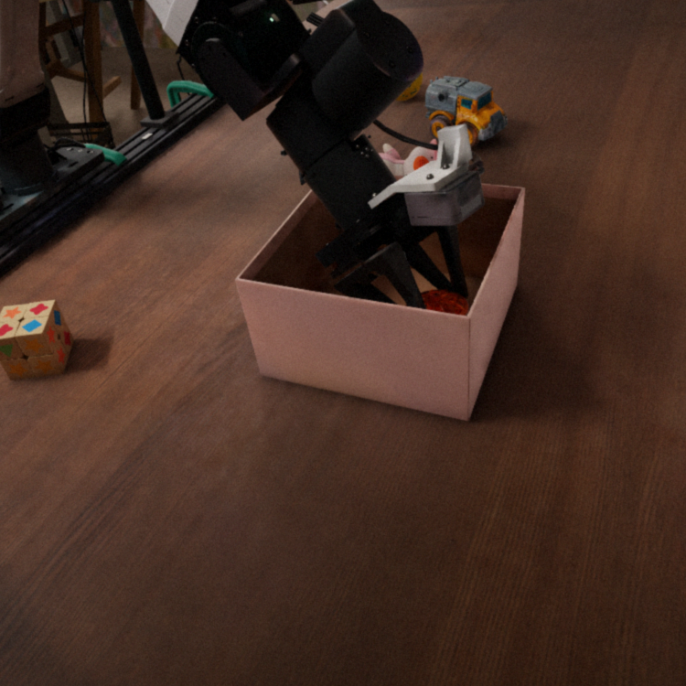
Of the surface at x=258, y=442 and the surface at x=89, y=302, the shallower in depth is the surface at x=258, y=442.
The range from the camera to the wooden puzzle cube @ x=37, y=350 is 58.9 centimetres.
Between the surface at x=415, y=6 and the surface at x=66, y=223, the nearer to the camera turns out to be the surface at x=66, y=223.
